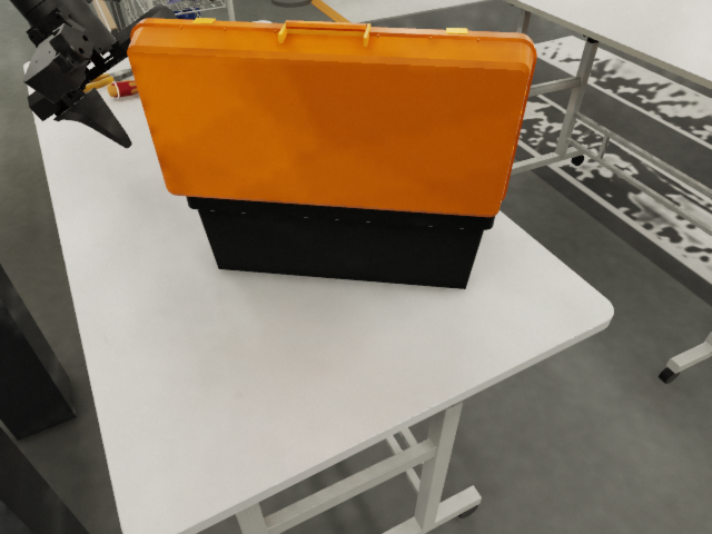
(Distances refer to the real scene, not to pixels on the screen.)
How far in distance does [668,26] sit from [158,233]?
1.397 metres

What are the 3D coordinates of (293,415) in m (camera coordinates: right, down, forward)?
(-0.066, 0.155, 0.567)

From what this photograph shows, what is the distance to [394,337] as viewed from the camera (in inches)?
25.37

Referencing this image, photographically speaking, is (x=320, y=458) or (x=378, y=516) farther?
(x=378, y=516)

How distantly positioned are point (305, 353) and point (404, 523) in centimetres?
69.1

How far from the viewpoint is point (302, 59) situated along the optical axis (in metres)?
0.458

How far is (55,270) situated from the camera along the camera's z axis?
1.829 meters

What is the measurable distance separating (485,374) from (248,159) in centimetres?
34.4

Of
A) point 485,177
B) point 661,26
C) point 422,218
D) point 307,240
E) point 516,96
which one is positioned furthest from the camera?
point 661,26

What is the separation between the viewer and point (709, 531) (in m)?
1.207

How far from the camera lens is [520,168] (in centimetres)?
213.6

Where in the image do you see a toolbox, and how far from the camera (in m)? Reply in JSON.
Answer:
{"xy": [374, 170], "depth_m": 0.525}

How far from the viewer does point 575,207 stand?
2076 millimetres

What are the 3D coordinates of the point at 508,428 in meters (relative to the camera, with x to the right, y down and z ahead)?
(0.392, 0.415, 1.392)

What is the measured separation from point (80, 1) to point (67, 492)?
1.156m

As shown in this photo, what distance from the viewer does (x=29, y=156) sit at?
2.359 meters

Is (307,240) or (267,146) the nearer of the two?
(267,146)

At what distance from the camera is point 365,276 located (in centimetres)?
70.4
